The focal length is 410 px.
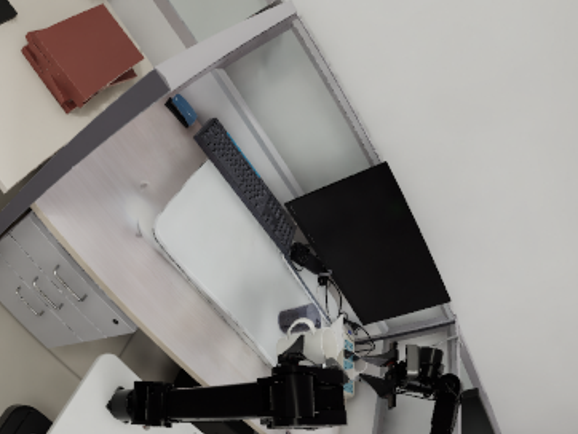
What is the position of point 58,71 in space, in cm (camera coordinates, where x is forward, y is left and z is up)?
(72.6, 48.2, 30.9)

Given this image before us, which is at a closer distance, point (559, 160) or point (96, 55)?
point (96, 55)

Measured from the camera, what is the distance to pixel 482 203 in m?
1.154

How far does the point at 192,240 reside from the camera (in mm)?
941

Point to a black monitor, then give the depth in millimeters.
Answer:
(366, 224), 1159 millimeters

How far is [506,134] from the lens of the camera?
101.1 centimetres

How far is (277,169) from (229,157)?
0.548ft

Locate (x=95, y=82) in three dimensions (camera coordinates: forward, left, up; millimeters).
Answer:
(793, 423, 297)

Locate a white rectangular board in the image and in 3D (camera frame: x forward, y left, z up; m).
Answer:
(248, 267), at (1.090, 0.109, -0.135)

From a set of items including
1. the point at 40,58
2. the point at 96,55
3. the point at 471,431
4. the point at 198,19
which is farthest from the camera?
the point at 471,431

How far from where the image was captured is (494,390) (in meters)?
1.681

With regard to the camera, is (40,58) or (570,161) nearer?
(40,58)

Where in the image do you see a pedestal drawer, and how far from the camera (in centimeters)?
(48, 335), 113.1 centimeters

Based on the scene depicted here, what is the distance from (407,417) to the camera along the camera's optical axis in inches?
48.12

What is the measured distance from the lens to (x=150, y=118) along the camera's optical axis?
3.353 ft

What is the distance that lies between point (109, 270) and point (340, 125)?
0.707 m

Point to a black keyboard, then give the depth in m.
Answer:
[229, 160], 1.123 m

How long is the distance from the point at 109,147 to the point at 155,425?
2.004 feet

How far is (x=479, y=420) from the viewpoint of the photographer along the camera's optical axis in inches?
58.48

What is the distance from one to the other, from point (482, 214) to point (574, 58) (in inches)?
21.75

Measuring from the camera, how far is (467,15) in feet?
2.825
